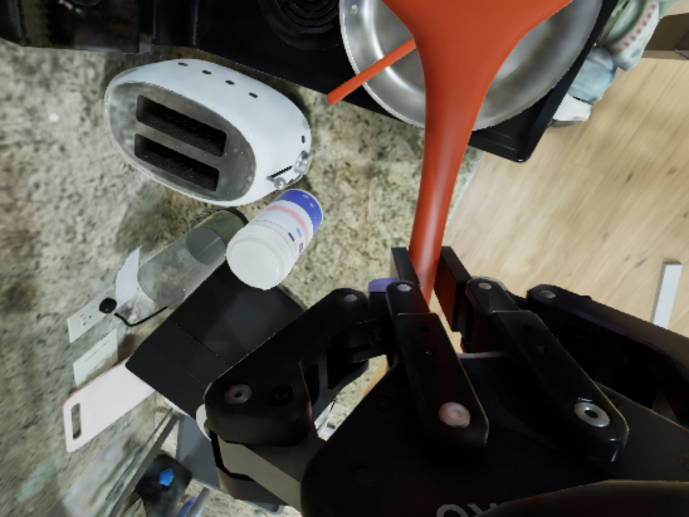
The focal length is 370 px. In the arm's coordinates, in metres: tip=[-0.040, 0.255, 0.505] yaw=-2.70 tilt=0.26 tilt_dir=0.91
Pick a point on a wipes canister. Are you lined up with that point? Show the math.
Wipes canister: pixel (267, 244)
Spot straight below the gripper: (437, 114)
Gap right in the picture ≈ -0.237 m
Gap up in the picture ≈ -0.181 m
Picture right, in the arm's axes = (cos(yaw), sin(yaw)) = (cos(-2.70), sin(-2.70)) = (-0.904, -0.427)
Picture up, in the arm's axes = (-sin(yaw), cos(yaw)) = (0.427, -0.904)
Move = gap right × picture right + gap up × picture up = -0.237 × (-0.904, -0.427) + (-0.181) × (0.427, -0.904) = (0.137, 0.265) m
Goal = tip + move = (-0.040, 0.255) + (0.137, 0.265) = (0.097, 0.520) m
Distance to move = √(0.137² + 0.265²) = 0.298 m
Lined up (within 0.02 m)? 0.298 ≥ 0.02, so no
